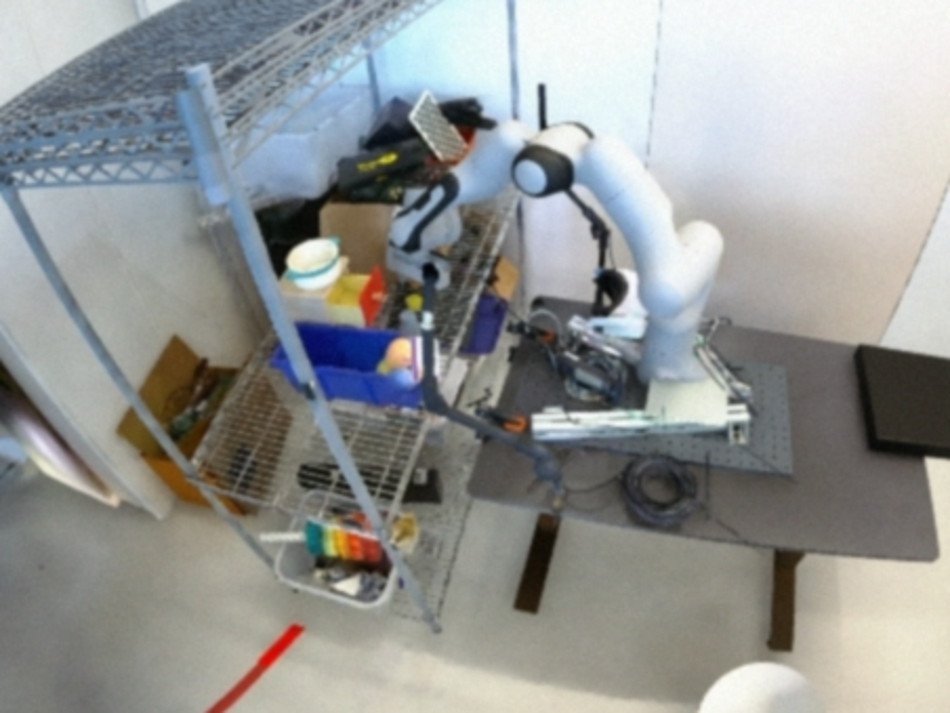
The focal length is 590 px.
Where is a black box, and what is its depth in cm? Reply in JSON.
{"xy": [381, 169], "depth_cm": 159.2}
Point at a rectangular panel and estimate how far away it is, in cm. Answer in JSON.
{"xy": [427, 116], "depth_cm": 177.0}
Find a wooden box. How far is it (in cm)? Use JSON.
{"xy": [356, 301], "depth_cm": 140.2}
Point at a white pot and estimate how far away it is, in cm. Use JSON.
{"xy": [310, 261], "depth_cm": 135.8}
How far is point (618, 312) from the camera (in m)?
1.288
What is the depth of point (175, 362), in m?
1.826
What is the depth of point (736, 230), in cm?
210.0
